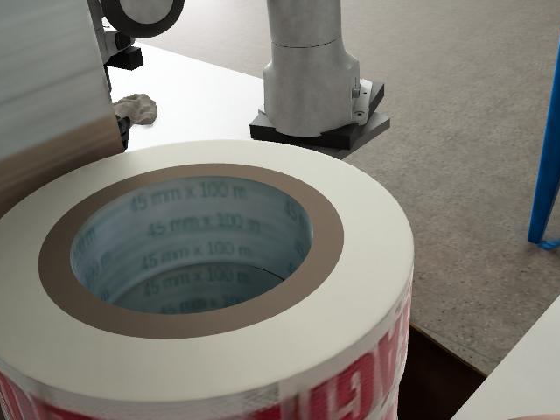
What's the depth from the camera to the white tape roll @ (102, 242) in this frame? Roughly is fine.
The white tape roll @ (102, 242) sits about 24 cm away.
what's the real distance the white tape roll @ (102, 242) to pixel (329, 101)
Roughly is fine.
It comes to 84 cm.
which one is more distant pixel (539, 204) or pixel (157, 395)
Pixel (539, 204) sits farther back.
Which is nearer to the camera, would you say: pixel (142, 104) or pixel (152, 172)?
The closer one is pixel (152, 172).
